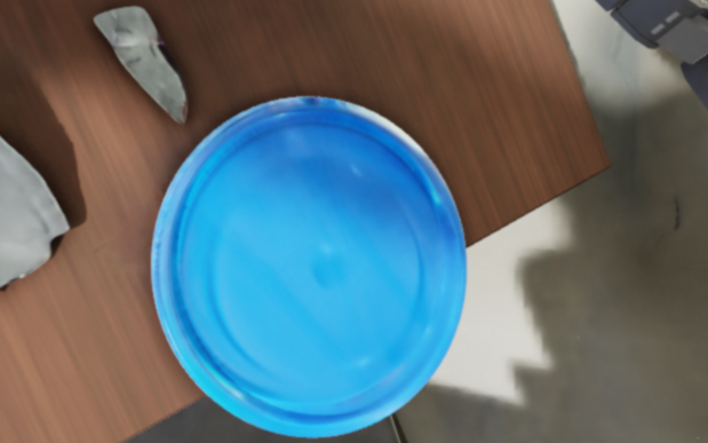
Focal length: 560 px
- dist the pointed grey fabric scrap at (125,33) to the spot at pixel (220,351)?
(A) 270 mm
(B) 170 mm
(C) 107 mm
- B
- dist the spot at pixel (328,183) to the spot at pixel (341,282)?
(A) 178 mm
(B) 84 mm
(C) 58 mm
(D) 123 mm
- C
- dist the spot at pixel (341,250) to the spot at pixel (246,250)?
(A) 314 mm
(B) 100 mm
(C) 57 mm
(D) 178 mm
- C
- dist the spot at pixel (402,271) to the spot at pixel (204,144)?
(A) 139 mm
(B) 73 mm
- A
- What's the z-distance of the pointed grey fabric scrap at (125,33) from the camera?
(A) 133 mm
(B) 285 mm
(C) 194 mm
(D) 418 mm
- B
